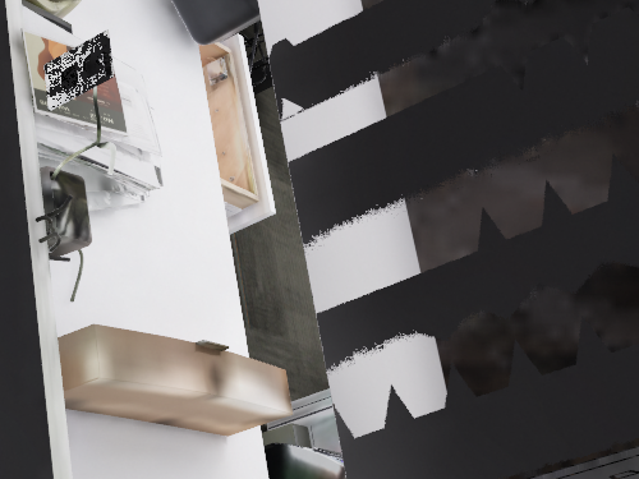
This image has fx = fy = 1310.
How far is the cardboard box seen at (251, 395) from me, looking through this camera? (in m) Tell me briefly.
1.97 meters or so.

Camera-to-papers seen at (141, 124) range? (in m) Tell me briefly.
I'd estimate 2.04 meters.

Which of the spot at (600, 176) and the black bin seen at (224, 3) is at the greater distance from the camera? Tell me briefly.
The black bin seen at (224, 3), I'd say.

